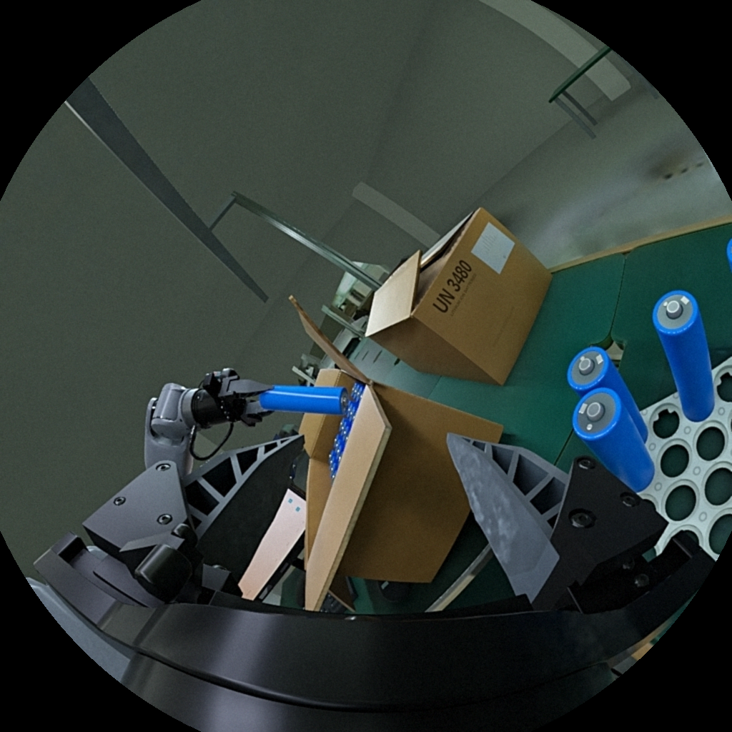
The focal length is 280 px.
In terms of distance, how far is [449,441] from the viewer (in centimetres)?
11.1

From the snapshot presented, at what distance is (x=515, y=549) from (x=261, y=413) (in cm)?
45.8

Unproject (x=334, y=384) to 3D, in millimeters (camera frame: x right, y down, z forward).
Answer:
(-90, 55, 800)

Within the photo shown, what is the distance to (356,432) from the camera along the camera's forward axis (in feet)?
0.904

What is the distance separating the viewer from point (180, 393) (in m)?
0.457

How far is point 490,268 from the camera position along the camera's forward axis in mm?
476

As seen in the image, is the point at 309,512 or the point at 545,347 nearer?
the point at 545,347

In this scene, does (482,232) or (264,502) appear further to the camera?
(482,232)

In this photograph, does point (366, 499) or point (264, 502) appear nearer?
point (264, 502)

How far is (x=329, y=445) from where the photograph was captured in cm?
79.1

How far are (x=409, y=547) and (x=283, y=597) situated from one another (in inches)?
32.37

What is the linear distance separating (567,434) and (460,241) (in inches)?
14.88

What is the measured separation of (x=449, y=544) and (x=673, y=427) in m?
0.348

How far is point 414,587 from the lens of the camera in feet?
1.237

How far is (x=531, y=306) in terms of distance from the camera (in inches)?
19.43

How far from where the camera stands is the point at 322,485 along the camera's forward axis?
0.632m

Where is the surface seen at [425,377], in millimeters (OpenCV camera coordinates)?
(192, 36, 874)

